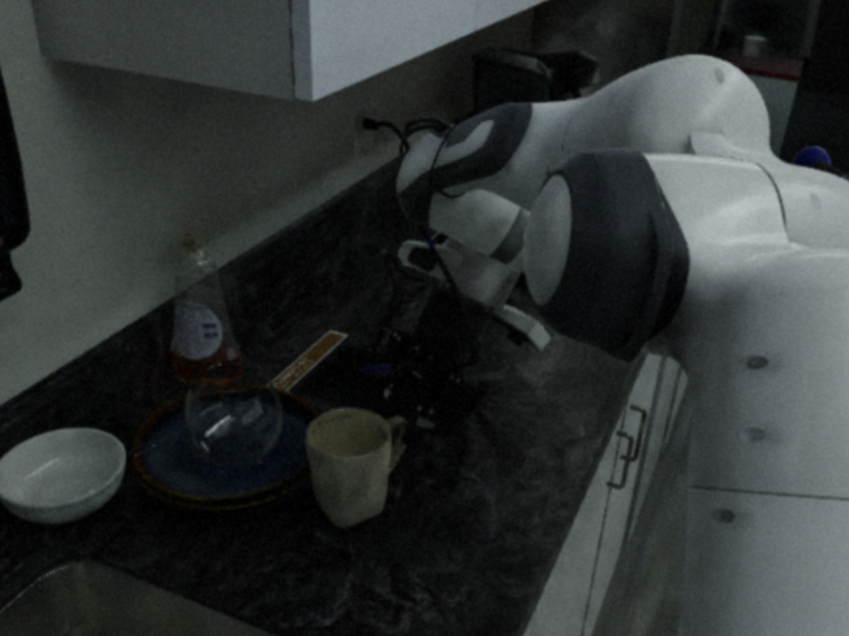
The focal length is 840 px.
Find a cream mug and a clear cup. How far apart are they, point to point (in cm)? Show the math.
Cream mug: pixel (349, 440), depth ≈ 98.2 cm
Clear cup: pixel (227, 409), depth ≈ 93.0 cm
Gap across the image ≈ 13.4 cm
Depth gap = 98.2 − 93.0 = 5.2 cm
Straight-line distance = √(gap across the image² + depth gap²) = √(13.4² + 5.2²) = 14.4 cm
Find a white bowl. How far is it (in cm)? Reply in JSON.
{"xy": [45, 471], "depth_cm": 99.1}
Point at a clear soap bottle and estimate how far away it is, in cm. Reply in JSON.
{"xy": [209, 331], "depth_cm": 114.0}
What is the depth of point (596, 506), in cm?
129.0
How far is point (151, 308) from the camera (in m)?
1.155
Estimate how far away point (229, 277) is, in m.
1.287
